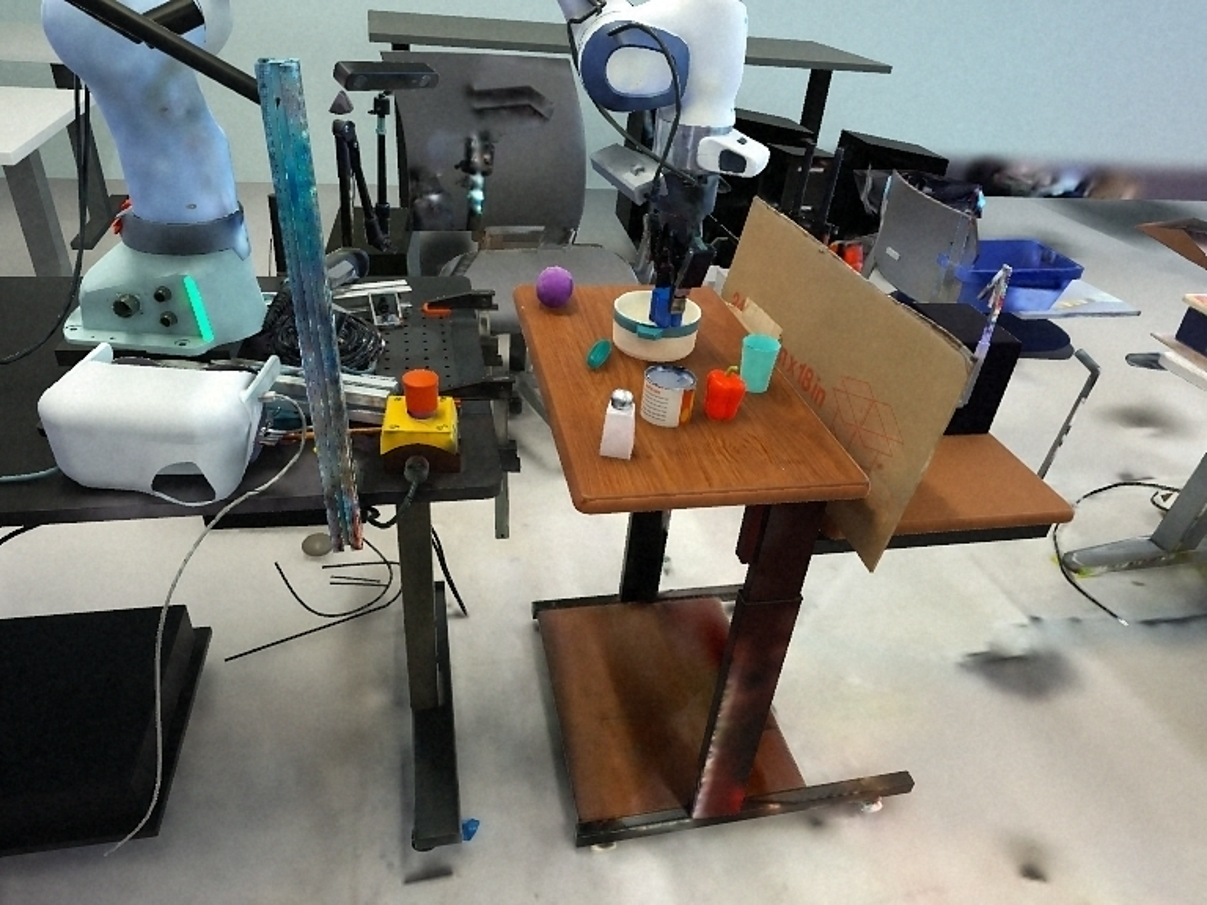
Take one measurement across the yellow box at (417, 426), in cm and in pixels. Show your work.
Actual span ≈ 8.3 cm
Endpoints: (382, 426), (458, 426)
Span in the image = 458 - 382 = 76 px
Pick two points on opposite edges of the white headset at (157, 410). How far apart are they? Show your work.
Actual span ≈ 13.2 cm
Endpoints: (151, 494), (161, 364)
Span in the image = √((161 - 151)² + (494 - 364)²) = 130 px
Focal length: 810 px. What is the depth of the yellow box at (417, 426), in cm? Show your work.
Distance = focal length · actual span / span in the image = 810 · 8.3 / 76 = 88.5 cm
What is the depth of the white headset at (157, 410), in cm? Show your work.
Distance = focal length · actual span / span in the image = 810 · 13.2 / 130 = 82.2 cm
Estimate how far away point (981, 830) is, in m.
1.41
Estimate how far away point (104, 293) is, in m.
0.92
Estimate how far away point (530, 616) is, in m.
1.75
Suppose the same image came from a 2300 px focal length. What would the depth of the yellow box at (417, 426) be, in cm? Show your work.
Distance = focal length · actual span / span in the image = 2300 · 8.3 / 76 = 251.2 cm
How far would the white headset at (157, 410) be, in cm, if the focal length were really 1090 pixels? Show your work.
Distance = focal length · actual span / span in the image = 1090 · 13.2 / 130 = 110.7 cm
